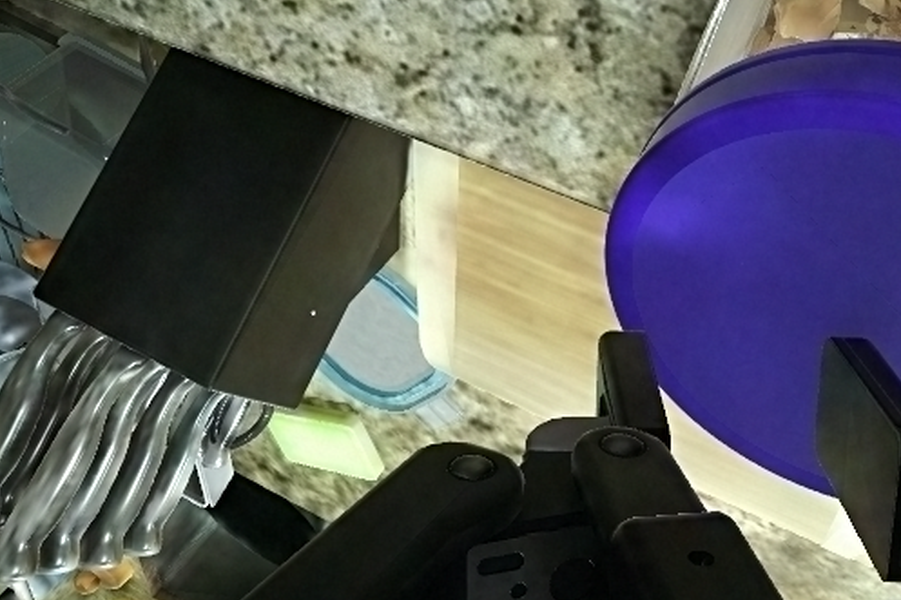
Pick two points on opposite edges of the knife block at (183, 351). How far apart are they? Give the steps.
Physical size ~ 15.3 cm
Edge pixels: (43, 273), (281, 407)
Size in pixels = sqrt((281 - 43)**2 + (407 - 273)**2) = 273 px
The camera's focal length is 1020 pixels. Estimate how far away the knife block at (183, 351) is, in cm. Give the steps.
Distance = focal length * physical size / size in pixels = 1020 * 15.3 / 273 = 57.2 cm
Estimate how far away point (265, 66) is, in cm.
52.1
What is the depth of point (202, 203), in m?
0.558
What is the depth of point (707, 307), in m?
0.225
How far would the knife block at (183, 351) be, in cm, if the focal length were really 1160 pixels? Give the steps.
Distance = focal length * physical size / size in pixels = 1160 * 15.3 / 273 = 65.0 cm
